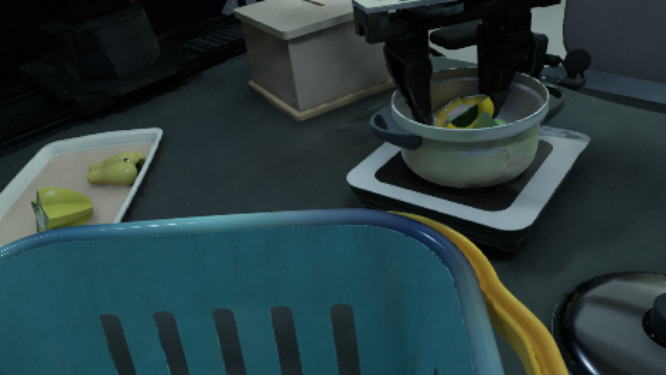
1. Please report the distance between the lens and the teal basket at x=55, y=312.
Roughly 26.8 centimeters.
2. Looking from the camera, how much further away is the point at x=424, y=14 than the point at x=416, y=360?
Roughly 10.9 centimeters.
3. So how far away from us is the white pot at x=484, y=166 in this picture?
Roughly 38.5 centimeters.
4. I need the depth offset of the point at x=201, y=276 relative to the point at x=532, y=347, please.
Roughly 7.2 centimeters.
5. Check: the point at x=47, y=105 nearer than 40 centimeters to camera?
Nope.
